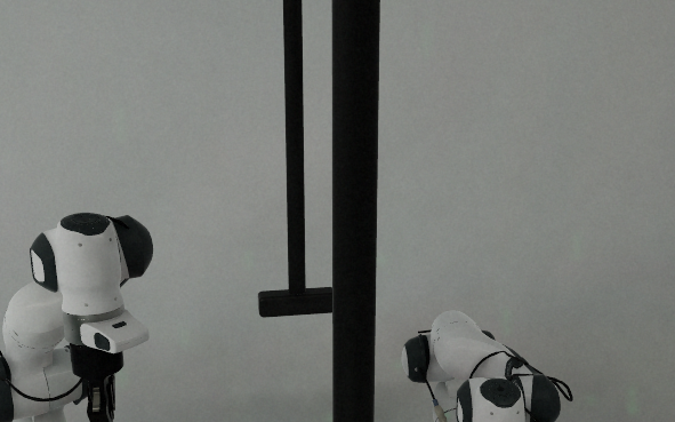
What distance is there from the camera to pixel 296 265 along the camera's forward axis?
3.553 feet

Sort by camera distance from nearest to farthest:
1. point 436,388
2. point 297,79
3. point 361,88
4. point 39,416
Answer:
point 361,88 → point 297,79 → point 39,416 → point 436,388

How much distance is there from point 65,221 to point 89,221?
0.033m

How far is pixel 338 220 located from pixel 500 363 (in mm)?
1354

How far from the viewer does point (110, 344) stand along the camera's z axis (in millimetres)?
1200

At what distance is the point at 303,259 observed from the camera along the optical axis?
1.085 meters

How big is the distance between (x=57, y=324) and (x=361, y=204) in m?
1.164

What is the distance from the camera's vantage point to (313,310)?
1.100 m

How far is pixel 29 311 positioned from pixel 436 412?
2.877 feet

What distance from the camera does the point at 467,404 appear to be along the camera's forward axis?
1509mm

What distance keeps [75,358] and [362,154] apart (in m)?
0.962

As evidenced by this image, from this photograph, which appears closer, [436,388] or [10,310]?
[10,310]

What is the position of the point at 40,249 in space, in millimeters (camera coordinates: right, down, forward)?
(-434, 57, 1260)

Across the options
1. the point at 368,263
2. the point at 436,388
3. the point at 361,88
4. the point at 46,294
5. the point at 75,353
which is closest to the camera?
the point at 361,88

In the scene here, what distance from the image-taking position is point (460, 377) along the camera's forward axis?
1755mm

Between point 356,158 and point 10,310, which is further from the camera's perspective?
point 10,310

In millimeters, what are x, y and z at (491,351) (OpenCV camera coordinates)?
(306, 279, 1711)

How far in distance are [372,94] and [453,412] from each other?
1579 mm

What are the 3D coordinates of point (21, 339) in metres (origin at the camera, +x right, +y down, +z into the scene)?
(-0.540, 0.218, 1.467)

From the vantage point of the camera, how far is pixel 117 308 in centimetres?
124.3

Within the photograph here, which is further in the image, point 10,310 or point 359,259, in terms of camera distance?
point 10,310

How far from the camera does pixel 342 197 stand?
0.411 metres

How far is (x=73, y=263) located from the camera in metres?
1.203
